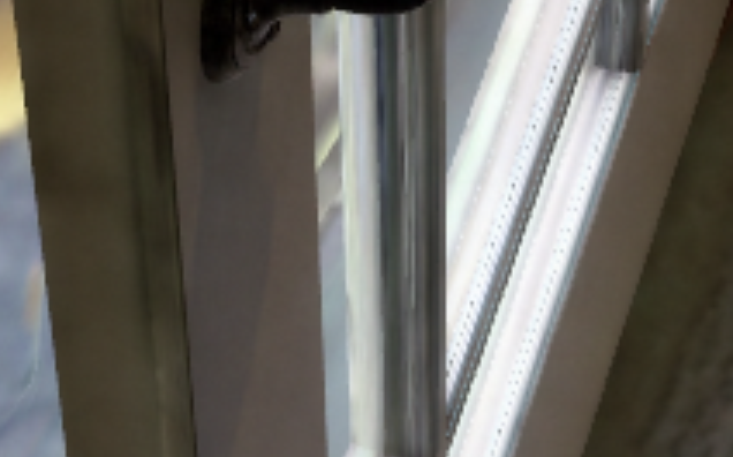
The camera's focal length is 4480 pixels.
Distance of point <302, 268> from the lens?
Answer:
1.48 metres
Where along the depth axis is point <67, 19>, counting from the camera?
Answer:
1.24 metres
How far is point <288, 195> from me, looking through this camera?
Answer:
1.44 metres
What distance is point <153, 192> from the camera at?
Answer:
1.29 metres
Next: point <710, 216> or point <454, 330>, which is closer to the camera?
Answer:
point <454, 330>
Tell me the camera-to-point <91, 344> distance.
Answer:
1.36 metres
